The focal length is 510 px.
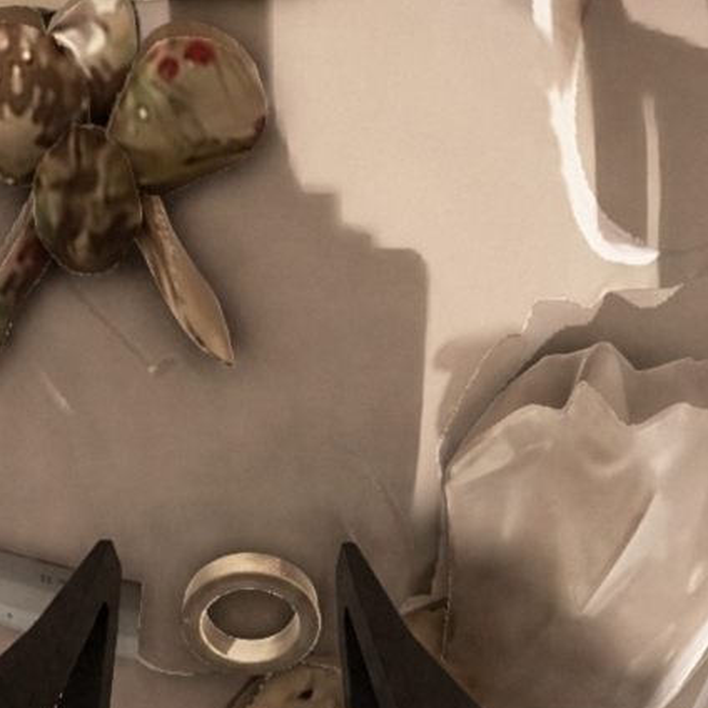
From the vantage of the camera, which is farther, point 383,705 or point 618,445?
point 618,445

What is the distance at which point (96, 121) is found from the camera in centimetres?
10.6

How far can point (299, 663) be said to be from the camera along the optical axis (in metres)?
0.14

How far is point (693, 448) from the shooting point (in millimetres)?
110

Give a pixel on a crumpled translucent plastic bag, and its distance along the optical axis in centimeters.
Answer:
(637, 526), 10.9 centimeters

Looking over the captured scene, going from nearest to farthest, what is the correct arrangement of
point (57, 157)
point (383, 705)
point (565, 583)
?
1. point (383, 705)
2. point (57, 157)
3. point (565, 583)

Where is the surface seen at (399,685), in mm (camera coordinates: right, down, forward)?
(10, 54, 73)

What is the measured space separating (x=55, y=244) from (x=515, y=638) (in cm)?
16.3

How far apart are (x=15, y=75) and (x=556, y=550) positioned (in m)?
0.18

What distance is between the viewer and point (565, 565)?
12.4 centimetres

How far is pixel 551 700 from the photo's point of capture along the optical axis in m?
0.12

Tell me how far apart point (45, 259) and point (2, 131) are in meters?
0.04

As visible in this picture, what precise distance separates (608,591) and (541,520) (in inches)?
1.09

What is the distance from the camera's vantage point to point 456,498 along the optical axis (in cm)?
13.5

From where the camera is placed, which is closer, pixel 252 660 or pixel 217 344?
pixel 217 344

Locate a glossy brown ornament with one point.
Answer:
(216, 109)

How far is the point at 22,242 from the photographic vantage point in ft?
0.34

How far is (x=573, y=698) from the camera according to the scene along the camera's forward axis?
4.54 inches

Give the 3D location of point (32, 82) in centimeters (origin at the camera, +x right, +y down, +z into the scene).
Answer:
(-7.4, -6.7, 9.4)
